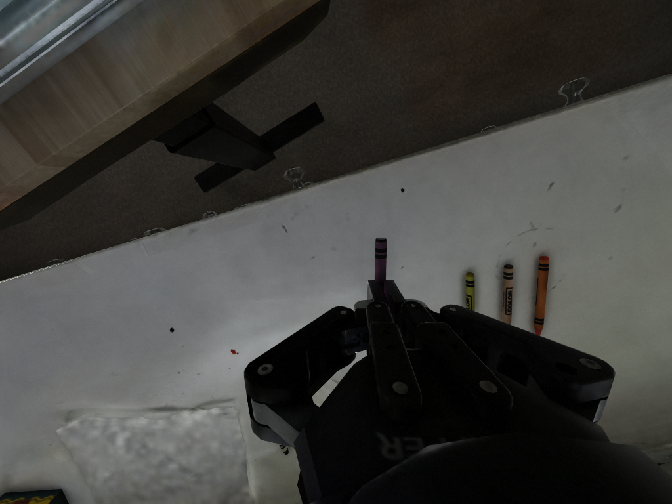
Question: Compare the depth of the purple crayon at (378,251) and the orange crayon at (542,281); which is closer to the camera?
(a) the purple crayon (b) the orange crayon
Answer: a

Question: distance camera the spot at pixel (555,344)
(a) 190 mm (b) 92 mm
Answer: b

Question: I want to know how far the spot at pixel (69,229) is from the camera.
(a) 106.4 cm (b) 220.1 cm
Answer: a

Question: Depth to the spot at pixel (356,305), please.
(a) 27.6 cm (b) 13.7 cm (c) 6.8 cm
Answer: b

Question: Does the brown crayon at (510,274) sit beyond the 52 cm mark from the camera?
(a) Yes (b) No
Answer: b

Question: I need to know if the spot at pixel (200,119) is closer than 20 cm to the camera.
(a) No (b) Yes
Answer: a

